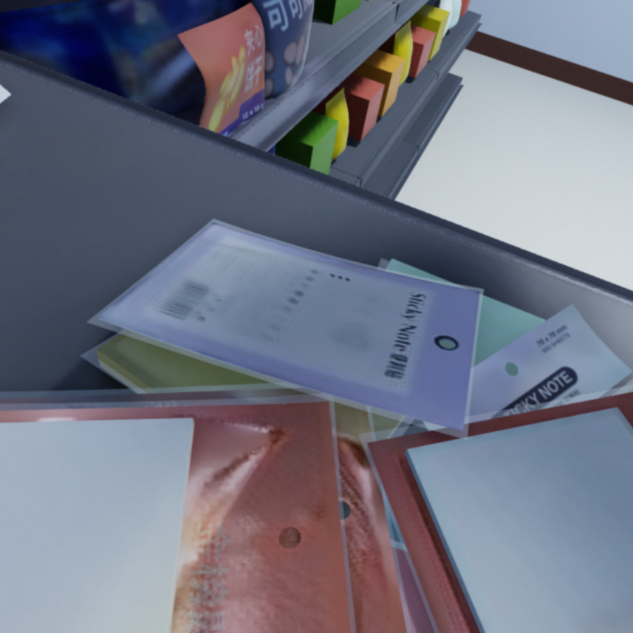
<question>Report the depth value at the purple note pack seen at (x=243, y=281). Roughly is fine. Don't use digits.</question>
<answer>Nine inches.</answer>
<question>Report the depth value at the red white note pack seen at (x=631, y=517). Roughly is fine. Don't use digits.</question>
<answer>Six inches.</answer>
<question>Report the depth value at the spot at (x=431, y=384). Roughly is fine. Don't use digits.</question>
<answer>Seven inches.</answer>
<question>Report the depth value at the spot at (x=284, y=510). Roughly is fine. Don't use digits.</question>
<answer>Six inches.</answer>
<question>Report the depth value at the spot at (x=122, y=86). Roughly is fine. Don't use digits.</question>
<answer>Twenty-five inches.</answer>
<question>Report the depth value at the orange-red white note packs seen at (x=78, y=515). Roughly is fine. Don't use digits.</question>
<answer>Five inches.</answer>
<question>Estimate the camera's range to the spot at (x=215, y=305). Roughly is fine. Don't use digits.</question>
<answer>Eight inches.</answer>
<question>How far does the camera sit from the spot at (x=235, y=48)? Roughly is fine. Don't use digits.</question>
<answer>Twenty-five inches.</answer>
